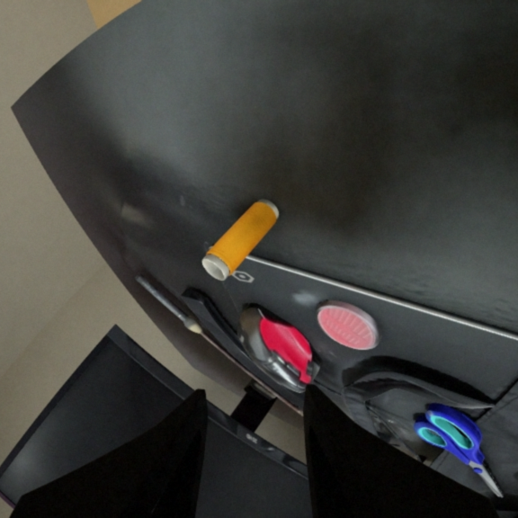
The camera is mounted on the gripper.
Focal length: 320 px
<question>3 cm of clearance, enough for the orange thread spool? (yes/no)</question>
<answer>yes</answer>
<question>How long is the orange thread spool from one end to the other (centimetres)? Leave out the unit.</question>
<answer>5.8</answer>
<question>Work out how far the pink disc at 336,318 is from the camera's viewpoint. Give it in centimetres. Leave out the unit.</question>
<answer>22.6</answer>
